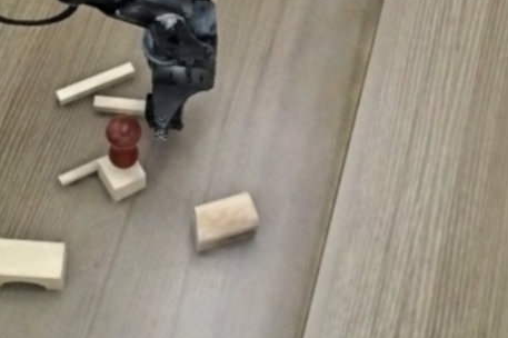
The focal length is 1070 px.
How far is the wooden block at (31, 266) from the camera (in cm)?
83.5
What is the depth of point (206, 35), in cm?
77.6
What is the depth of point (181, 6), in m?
0.73
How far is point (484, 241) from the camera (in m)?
0.77
